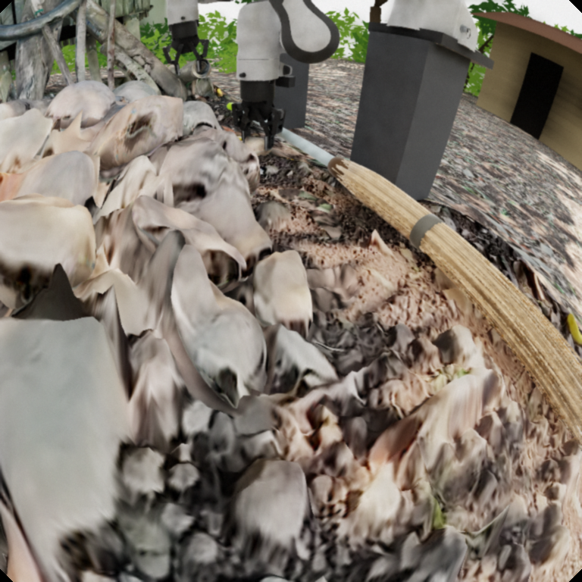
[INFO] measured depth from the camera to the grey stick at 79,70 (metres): 0.521
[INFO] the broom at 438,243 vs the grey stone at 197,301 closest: grey stone
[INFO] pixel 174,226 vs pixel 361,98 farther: pixel 361,98
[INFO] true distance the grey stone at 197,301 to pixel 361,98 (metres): 0.512
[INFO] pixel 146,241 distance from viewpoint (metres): 0.198
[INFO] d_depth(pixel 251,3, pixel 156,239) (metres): 0.113
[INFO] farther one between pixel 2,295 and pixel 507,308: pixel 507,308
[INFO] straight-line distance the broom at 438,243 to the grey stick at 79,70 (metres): 1.151
